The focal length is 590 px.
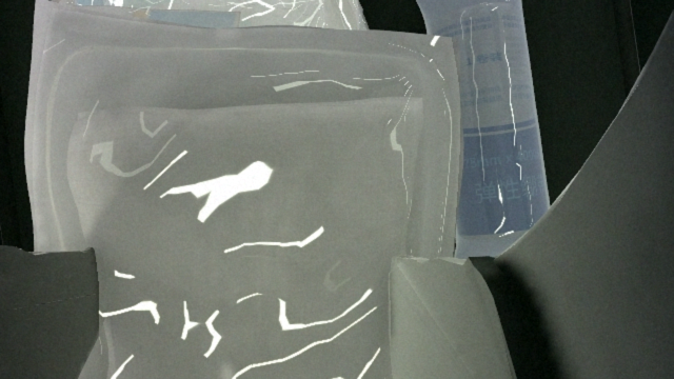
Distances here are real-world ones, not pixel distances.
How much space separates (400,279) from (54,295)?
0.199 feet

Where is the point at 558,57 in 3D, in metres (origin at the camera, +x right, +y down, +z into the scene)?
(0.083, -0.049, 0.221)

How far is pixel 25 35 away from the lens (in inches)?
8.46

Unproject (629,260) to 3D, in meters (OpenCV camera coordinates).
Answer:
(0.015, 0.004, 0.031)

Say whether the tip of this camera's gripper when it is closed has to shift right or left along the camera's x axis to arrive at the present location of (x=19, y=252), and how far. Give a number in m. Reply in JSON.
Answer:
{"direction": "left", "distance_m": 0.030}

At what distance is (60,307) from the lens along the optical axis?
4.14 inches

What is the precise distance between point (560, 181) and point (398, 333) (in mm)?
137

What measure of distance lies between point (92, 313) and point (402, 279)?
0.063 meters

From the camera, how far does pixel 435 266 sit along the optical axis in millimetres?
69

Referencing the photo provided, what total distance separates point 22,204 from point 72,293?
127 mm

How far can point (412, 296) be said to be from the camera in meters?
0.091

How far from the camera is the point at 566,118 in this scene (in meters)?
0.221

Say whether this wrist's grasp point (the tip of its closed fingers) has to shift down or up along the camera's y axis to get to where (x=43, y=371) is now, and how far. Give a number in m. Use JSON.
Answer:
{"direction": "down", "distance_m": 0.020}

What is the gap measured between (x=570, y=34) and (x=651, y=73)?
213mm

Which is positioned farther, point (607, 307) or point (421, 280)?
point (421, 280)

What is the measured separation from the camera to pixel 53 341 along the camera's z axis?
4.04 inches

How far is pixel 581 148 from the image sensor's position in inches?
8.69

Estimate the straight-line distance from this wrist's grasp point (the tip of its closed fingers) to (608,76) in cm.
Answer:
16.7

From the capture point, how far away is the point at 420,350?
8.4 cm

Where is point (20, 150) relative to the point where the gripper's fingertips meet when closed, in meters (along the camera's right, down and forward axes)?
(-0.096, -0.025, 0.095)

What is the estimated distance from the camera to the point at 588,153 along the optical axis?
8.69 inches

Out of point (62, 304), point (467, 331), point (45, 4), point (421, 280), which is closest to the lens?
point (467, 331)

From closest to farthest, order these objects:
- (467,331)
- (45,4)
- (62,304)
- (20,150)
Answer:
(467,331) → (62,304) → (45,4) → (20,150)

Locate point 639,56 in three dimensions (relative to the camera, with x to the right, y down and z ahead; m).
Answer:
(0.115, -0.050, 0.223)

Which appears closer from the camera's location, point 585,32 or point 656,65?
point 656,65

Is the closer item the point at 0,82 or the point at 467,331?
the point at 467,331
